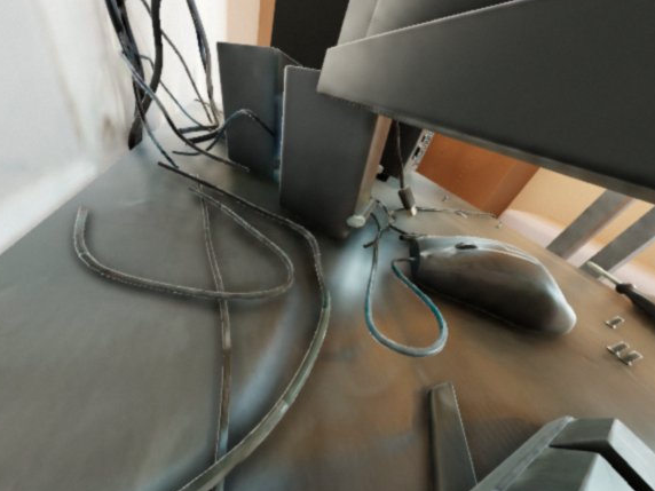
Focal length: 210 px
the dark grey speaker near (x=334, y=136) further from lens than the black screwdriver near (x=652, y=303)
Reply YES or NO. NO
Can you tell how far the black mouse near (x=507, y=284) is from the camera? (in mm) About 130 millimeters
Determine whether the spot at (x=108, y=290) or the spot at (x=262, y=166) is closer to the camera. The spot at (x=108, y=290)
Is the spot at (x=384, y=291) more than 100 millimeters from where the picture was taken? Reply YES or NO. YES
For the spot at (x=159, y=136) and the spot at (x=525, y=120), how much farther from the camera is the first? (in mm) About 218 millimeters
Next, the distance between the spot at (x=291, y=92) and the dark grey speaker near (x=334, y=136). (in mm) About 40 millimeters
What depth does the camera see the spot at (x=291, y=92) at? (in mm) About 137 millimeters
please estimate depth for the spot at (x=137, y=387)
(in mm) About 67 millimeters
